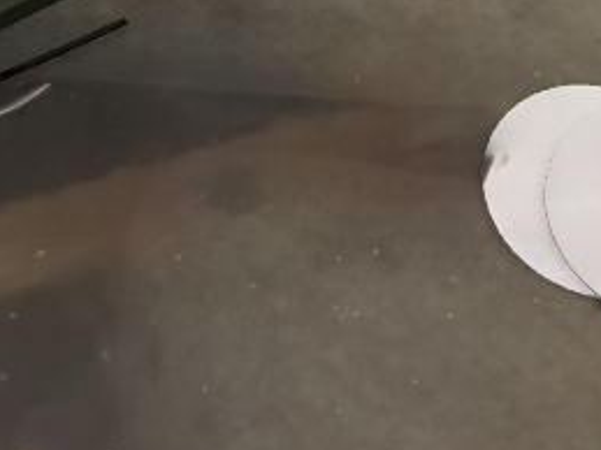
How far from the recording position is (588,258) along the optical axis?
0.860 meters

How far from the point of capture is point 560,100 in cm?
91.8

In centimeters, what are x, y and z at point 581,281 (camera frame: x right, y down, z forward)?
(23.5, 4.5, 85.6)

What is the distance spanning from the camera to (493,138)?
2.953 ft

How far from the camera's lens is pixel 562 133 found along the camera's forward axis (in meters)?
0.906

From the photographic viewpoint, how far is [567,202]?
0.877m

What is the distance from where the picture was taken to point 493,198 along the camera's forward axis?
2.882 ft

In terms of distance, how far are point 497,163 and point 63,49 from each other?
0.410 metres

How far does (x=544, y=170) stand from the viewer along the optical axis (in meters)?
0.891

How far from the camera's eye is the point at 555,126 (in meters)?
0.908

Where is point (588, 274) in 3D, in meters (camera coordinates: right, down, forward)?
(0.240, 0.039, 0.854)

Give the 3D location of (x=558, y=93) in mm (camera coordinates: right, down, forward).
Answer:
(237, -122, 921)

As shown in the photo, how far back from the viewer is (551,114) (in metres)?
0.912
